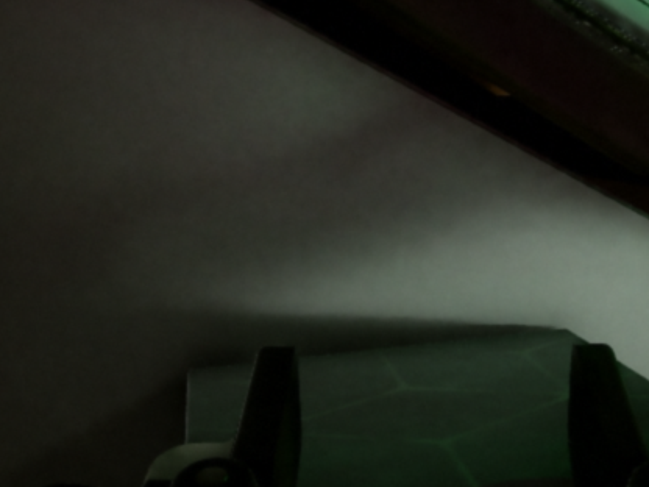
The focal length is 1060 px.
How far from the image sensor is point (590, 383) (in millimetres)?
173

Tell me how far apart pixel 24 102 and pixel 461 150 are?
0.12 m

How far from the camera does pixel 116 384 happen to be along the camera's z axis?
29.4cm

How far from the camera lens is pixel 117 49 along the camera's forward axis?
28.3cm

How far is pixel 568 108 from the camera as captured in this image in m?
0.30

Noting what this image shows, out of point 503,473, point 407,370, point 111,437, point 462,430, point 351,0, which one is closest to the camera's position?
point 503,473

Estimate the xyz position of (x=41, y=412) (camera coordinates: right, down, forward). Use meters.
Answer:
(-0.076, 0.046, 0.293)

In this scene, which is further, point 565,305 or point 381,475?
point 565,305

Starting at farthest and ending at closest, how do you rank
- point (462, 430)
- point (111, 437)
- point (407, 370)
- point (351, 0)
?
point (351, 0) → point (111, 437) → point (407, 370) → point (462, 430)

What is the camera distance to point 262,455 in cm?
16.0

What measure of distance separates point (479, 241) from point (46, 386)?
0.411ft

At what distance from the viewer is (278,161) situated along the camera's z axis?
0.956 feet

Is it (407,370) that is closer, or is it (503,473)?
(503,473)

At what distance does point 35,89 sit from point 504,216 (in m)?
0.13

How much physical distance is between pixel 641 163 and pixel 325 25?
62.5cm

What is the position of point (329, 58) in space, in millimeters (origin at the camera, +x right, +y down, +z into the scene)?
(2, -50, 289)

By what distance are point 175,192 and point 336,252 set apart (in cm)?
4.7

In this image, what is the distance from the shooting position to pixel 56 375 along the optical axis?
292mm

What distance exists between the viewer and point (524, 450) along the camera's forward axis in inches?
8.22

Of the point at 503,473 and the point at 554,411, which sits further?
the point at 554,411

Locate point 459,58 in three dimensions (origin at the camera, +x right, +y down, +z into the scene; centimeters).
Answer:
(4.0, -5.5, 31.5)

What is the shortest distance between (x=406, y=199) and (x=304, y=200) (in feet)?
0.09

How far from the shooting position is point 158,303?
29.3 centimetres
